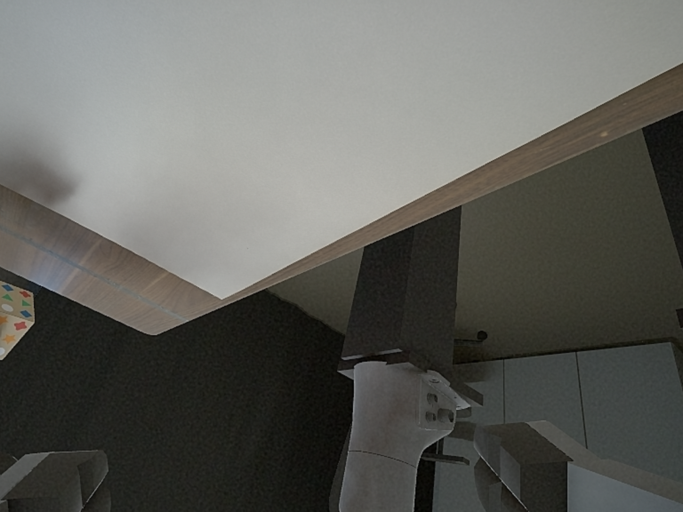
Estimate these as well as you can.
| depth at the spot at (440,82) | 10.3 in |
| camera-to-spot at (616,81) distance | 9.6 in |
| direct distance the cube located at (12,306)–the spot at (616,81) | 20.8 in |
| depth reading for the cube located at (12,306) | 14.9 in |
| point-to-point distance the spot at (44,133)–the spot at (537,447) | 18.3 in |
